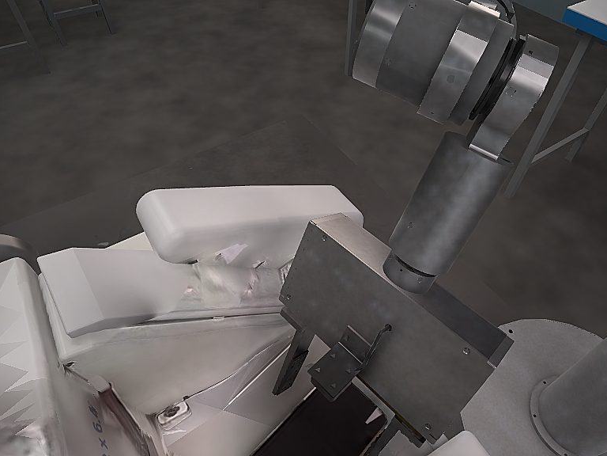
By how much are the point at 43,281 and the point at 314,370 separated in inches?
8.67

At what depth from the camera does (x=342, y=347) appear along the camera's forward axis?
324 millimetres

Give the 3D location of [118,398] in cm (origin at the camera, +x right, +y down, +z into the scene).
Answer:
(-15.6, 14.4, 36.7)

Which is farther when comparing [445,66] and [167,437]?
[167,437]

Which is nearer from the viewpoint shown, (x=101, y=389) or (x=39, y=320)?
(x=39, y=320)

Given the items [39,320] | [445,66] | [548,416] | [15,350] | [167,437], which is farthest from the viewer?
[548,416]

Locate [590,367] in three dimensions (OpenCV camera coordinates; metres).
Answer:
(0.535, 0.259, 0.755)

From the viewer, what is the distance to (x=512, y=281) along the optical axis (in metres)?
1.49

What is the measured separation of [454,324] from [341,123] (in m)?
1.92

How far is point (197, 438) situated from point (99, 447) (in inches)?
6.24

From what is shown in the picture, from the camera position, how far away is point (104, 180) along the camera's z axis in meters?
1.86

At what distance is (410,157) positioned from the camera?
193.7cm

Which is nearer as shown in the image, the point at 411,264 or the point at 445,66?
the point at 445,66

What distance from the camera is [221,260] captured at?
1.487ft

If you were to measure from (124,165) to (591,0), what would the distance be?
6.080 ft

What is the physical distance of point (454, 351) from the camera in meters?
0.27

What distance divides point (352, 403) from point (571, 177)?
1.86 m

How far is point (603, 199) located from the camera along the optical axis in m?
1.75

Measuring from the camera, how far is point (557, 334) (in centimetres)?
106.4

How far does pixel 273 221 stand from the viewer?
467 millimetres

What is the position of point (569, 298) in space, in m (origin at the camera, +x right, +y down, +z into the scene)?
(0.942, 0.247, 1.441)

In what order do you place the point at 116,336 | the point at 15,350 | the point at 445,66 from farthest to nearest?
1. the point at 116,336
2. the point at 15,350
3. the point at 445,66

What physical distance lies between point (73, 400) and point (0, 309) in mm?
80
